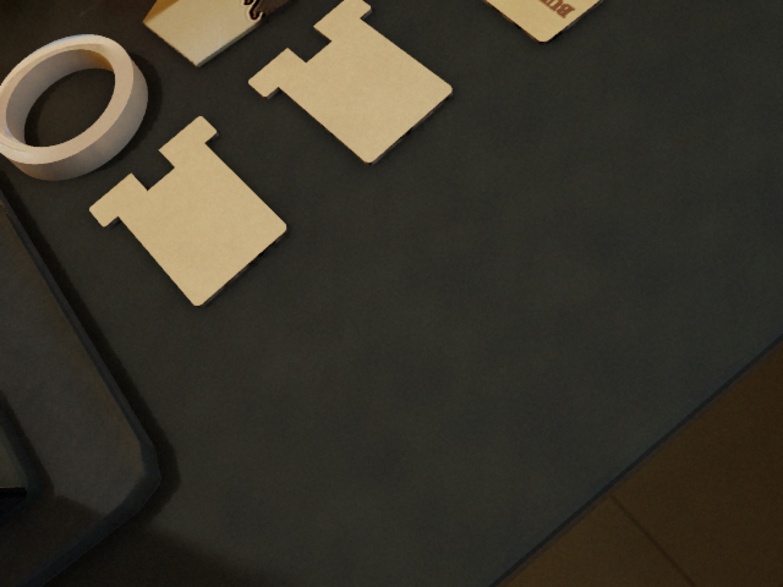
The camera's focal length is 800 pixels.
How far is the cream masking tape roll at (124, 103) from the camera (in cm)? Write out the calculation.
Real size ≈ 9.5 cm
Edges: (5, 155), (132, 60)
Size in pixels = √((132 − 5)² + (155 − 60)²) = 159 px
Distance = focal length × real size / size in pixels = 800 × 9.5 / 159 = 47.8 cm
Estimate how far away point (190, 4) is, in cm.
52.2
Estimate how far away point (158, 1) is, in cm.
53.0
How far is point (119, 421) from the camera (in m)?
0.388
